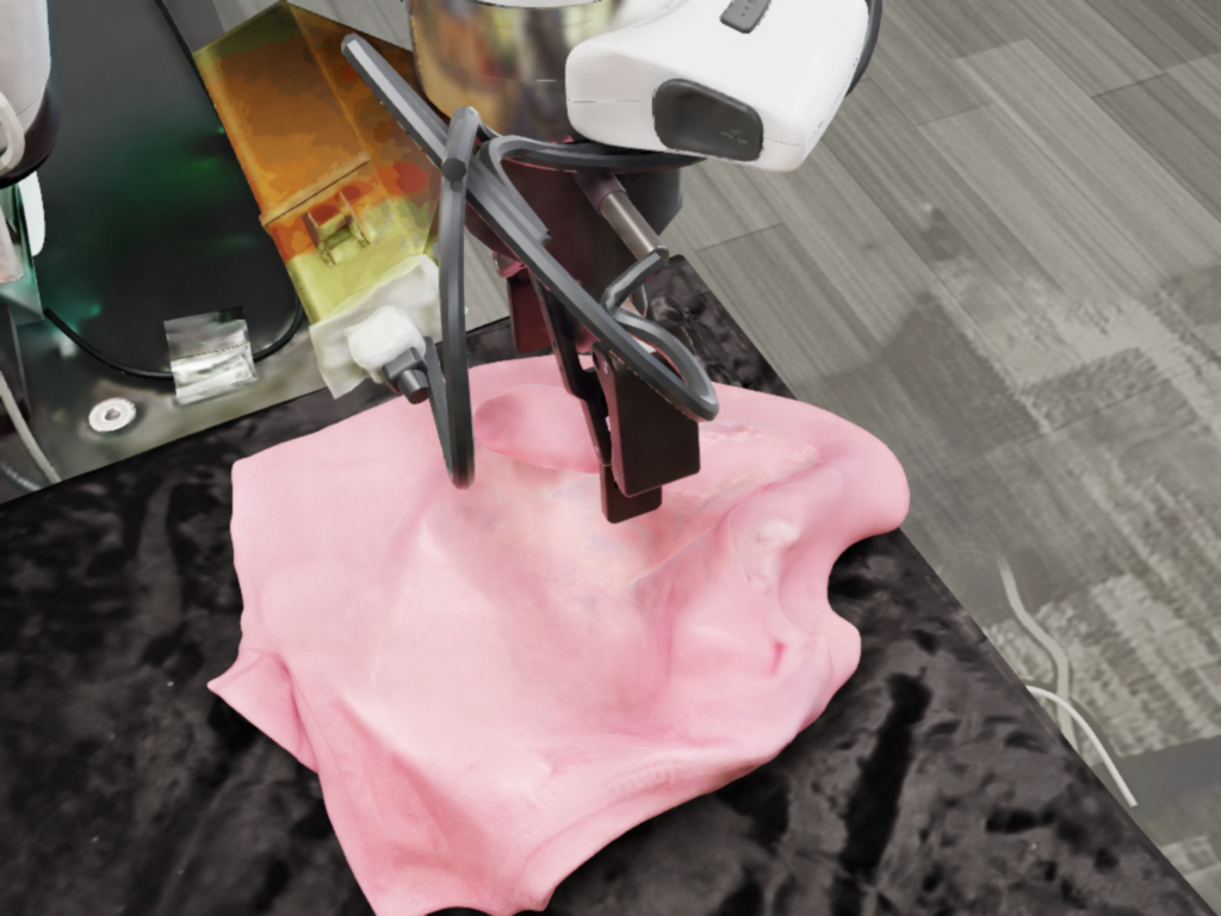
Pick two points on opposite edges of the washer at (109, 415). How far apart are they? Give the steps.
Physical size ≈ 2.2 cm
Opposite edges: (89, 415), (135, 415)
Apparent size = 135 − 89 = 46 px
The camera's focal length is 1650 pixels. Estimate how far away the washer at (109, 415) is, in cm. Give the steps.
Depth = focal length × physical size / apparent size = 1650 × 2.2 / 46 = 78.9 cm
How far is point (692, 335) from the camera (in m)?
0.739
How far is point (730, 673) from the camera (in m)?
0.581
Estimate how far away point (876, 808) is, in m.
0.588
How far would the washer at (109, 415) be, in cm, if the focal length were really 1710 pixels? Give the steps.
Depth = focal length × physical size / apparent size = 1710 × 2.2 / 46 = 81.8 cm
